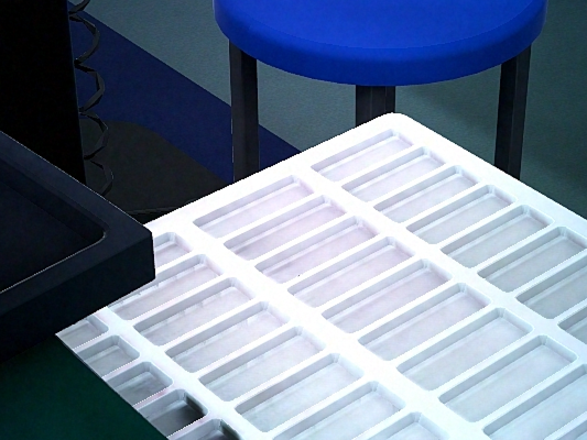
Q1. Looking at this photo, would you say the point at (46, 211) is nearer to the camera than the point at (199, 124)? True or false?
A1. true

Q2. Please determine how far apart the point at (579, 293) and the point at (138, 382) are. Report lengths in millimeters.
A2. 239

Q3. Next, the distance between the point at (369, 70) and the point at (245, 216). Report lengths in millimeters.
A3. 508

Q4. How far apart are the point at (88, 307) and the point at (199, 124) in real space, point to point? Report lengths in millimeters.
A4. 1559

Q5. Does the gap between the lens and the point at (88, 307) exceed 300 millimetres? True or false?
A5. true

Q6. Under 570 millimetres from the camera, the point at (138, 382)? True or false?
A6. false

